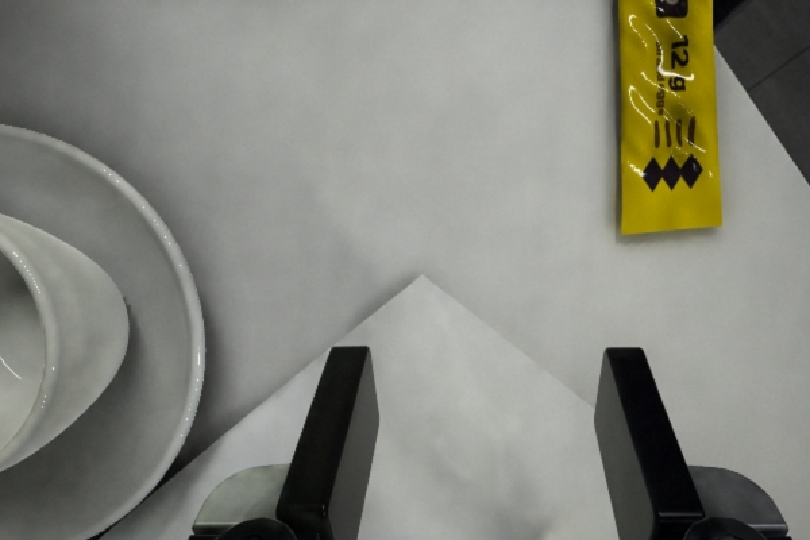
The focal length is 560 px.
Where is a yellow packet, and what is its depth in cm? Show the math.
Position in the image: (666, 118)
Edge pixels: (621, 117), (716, 116)
Size in the image = √((716 − 621)² + (117 − 116)²) = 95 px
Actual size ≈ 2.9 cm
Distance = focal length × actual size / size in the image = 560 × 2.9 / 95 = 17.1 cm
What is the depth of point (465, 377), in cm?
17.5
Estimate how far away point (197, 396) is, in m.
0.155
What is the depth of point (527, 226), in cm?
17.5
